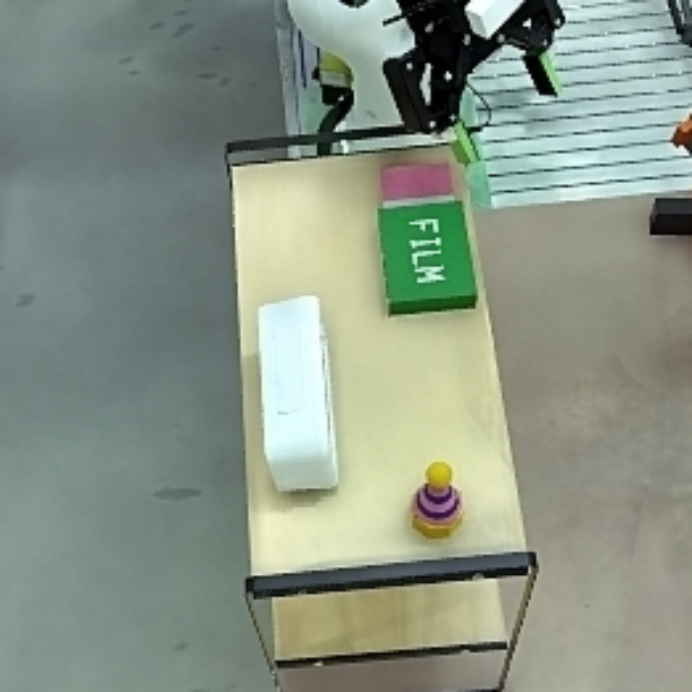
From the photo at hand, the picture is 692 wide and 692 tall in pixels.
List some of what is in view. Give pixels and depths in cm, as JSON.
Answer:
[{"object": "film pack", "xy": [413, 281], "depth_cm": 92.6}]

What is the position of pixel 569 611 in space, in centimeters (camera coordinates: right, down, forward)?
(22.2, 26.4, 114.7)

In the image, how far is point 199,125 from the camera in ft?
8.746

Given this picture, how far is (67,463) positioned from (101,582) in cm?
26.2

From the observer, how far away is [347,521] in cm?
83.9

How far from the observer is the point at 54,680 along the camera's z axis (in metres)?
1.990

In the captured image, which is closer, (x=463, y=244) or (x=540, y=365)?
(x=463, y=244)

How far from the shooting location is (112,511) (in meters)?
2.162

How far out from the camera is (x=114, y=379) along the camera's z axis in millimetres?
2318

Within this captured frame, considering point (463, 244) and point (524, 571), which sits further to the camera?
point (463, 244)

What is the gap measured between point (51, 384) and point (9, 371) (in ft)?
0.320

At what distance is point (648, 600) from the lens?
115.0 centimetres

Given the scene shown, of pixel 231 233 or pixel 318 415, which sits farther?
pixel 231 233

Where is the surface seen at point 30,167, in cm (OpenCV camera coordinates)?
(-70.9, -39.8, 262.2)

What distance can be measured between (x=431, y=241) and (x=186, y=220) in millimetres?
1642

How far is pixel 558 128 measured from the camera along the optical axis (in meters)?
1.665

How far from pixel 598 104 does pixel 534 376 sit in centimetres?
55.7

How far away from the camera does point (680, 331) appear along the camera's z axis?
1.316m
